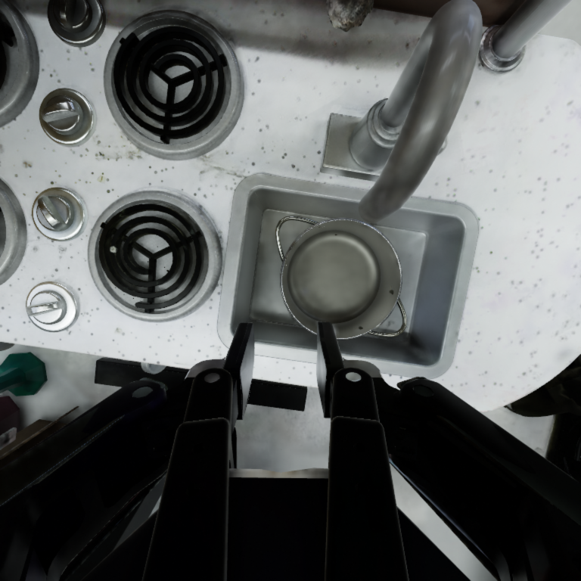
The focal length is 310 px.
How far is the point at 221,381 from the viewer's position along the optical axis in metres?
0.091

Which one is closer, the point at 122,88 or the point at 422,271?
the point at 122,88

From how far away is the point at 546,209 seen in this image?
1.035 ft

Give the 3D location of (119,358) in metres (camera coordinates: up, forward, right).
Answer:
(-0.072, 0.329, -0.183)

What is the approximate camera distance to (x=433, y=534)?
96.8cm

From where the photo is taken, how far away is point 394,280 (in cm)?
34.0

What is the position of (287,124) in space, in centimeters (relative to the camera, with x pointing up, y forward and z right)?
(16.6, 30.8, -0.3)

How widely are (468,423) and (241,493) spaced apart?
0.183ft

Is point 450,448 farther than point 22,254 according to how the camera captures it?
No

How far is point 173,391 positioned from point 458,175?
33.4 centimetres

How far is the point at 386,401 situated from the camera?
0.296ft

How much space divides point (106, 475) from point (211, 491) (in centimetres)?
4.1

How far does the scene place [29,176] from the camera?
12.28 inches

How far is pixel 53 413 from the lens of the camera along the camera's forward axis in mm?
926

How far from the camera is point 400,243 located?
384 millimetres

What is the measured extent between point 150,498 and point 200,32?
0.604 metres

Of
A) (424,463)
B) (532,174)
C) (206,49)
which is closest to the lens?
(424,463)
